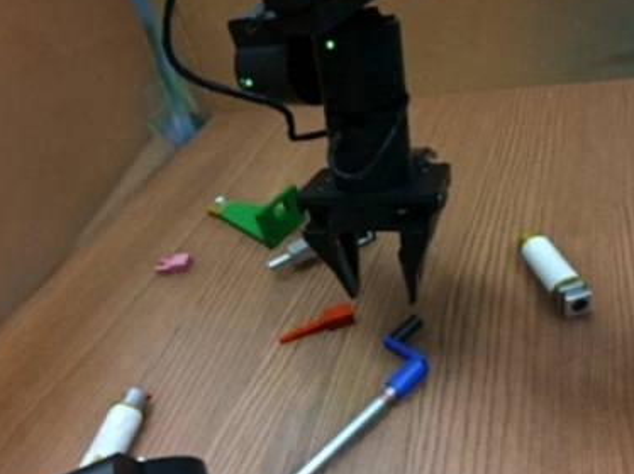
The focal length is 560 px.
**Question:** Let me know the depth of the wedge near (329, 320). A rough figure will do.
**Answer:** ~54cm

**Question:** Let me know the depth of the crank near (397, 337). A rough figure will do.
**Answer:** ~50cm

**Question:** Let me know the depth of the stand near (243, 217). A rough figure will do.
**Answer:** ~74cm

